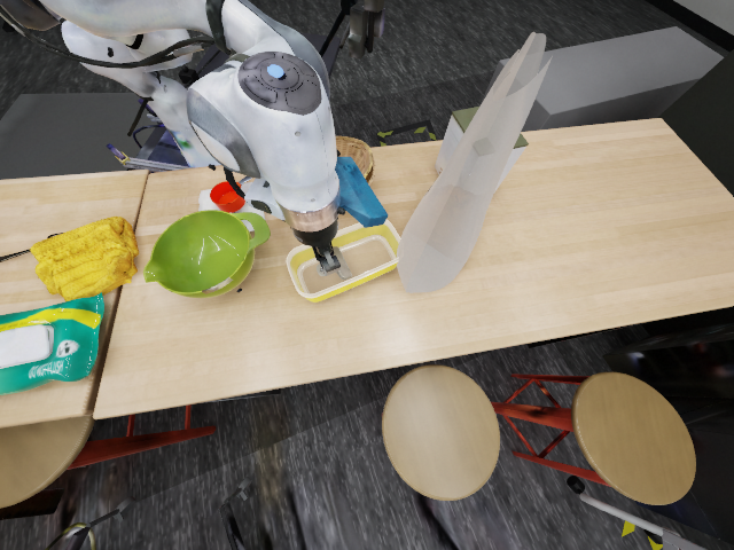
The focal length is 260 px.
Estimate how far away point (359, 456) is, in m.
1.25
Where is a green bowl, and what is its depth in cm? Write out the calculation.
Location: (215, 240)
Edge pixels: (163, 231), (250, 269)
Span in the image = √((250 - 163)² + (269 - 231)²) = 95 px
Real span ≈ 19.4 cm
Distance from the camera = focal length × real span / span in the image = 260 × 19.4 / 95 = 53.1 cm
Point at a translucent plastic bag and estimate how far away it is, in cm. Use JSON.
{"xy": [486, 150], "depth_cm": 22.7}
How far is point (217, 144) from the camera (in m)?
0.27
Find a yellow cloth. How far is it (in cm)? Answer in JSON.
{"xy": [70, 266], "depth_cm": 54.0}
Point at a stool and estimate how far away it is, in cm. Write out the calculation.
Location: (444, 463)
Edge pixels: (382, 432), (499, 432)
Span in the image = 499 - 382 = 117 px
Real span ≈ 33.6 cm
Distance from the camera = focal length × real span / span in the image = 260 × 33.6 / 117 = 74.7 cm
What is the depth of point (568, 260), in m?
0.61
